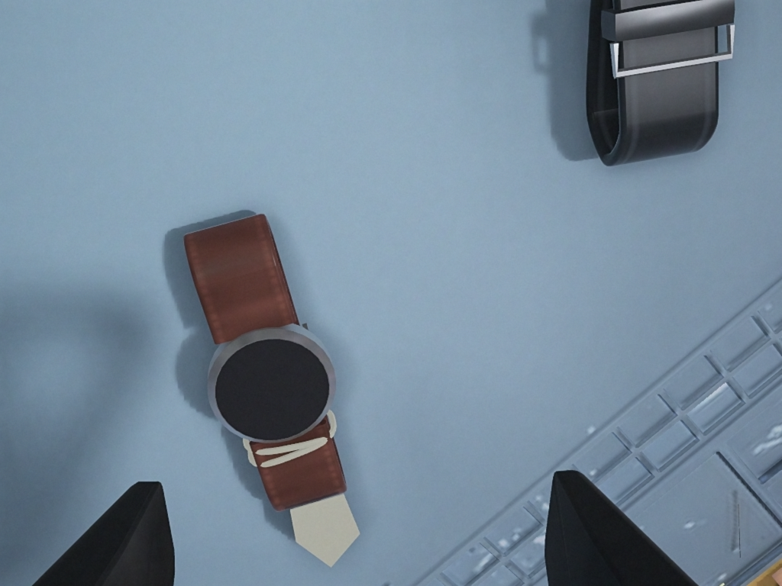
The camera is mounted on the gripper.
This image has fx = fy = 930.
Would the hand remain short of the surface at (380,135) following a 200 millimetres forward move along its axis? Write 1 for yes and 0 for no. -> 0
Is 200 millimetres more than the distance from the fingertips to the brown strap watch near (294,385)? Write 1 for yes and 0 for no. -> 1
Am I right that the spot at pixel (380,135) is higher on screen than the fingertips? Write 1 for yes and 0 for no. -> 1.
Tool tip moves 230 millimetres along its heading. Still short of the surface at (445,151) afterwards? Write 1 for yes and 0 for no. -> 0
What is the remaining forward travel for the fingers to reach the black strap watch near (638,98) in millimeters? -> 97 millimetres or so.
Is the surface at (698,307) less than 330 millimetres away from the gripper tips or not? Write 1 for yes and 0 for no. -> 1
